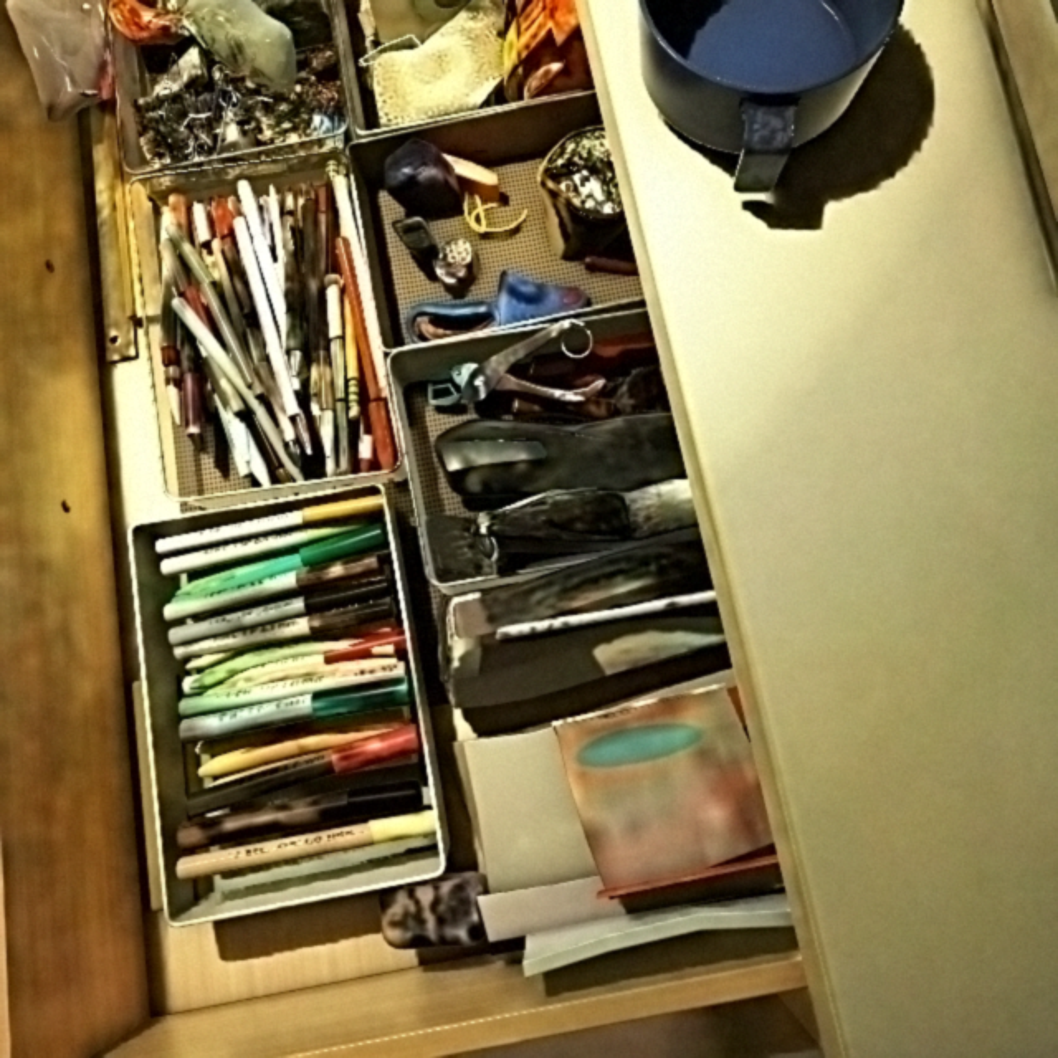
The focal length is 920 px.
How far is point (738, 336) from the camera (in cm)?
39.3
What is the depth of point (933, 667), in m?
0.359
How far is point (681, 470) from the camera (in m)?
0.533
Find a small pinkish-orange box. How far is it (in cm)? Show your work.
Pixel: (673, 776)
Endpoints: (644, 701), (685, 881)
Size in the image = √((685 − 644)² + (881 − 701)²) = 185 px
True size ≈ 8.9 cm
Distance = focal length × true size ÷ size in the image = 920 × 8.9 ÷ 185 = 44.3 cm
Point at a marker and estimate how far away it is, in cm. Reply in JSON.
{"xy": [309, 767], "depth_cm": 51.4}
